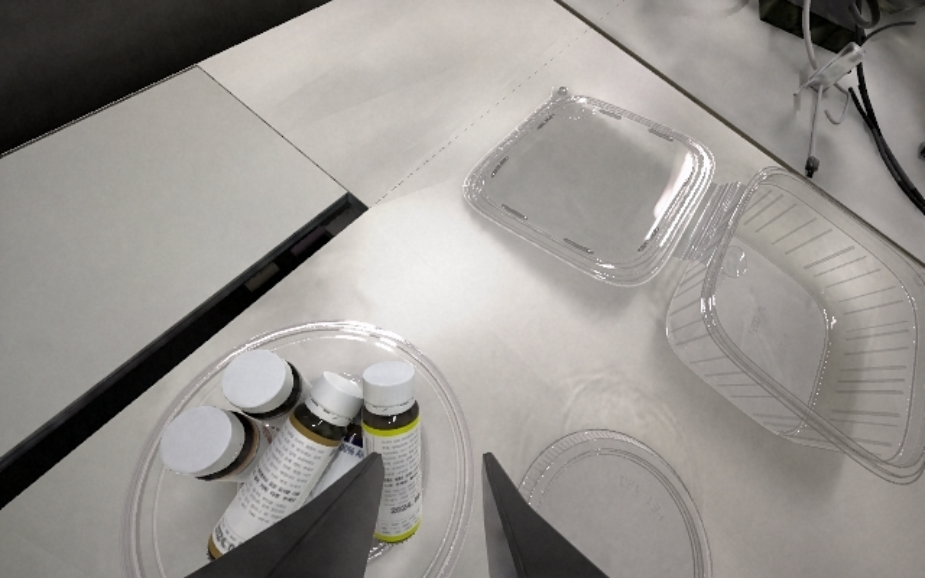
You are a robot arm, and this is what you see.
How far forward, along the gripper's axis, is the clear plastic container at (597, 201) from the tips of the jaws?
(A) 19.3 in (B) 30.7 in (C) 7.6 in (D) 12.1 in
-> C
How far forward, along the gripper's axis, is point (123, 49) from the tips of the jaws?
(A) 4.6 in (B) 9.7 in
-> B
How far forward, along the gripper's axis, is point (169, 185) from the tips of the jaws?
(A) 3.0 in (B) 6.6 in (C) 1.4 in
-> B
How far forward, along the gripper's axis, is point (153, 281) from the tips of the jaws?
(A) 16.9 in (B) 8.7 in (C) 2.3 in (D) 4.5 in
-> D
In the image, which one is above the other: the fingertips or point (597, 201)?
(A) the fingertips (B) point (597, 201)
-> B
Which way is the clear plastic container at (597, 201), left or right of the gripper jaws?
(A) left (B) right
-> B
